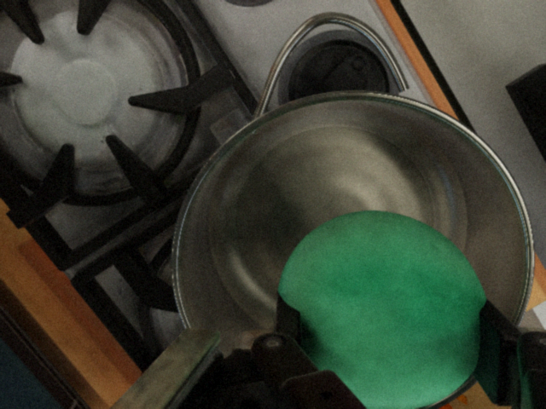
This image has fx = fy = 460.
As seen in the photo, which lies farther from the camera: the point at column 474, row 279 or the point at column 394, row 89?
the point at column 394, row 89
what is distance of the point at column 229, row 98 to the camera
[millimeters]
about 234 mm
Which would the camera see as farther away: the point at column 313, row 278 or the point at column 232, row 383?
the point at column 313, row 278
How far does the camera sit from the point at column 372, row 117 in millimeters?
about 207 mm
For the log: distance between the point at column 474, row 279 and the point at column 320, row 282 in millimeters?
about 49 mm
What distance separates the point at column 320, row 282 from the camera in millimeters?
about 137 mm
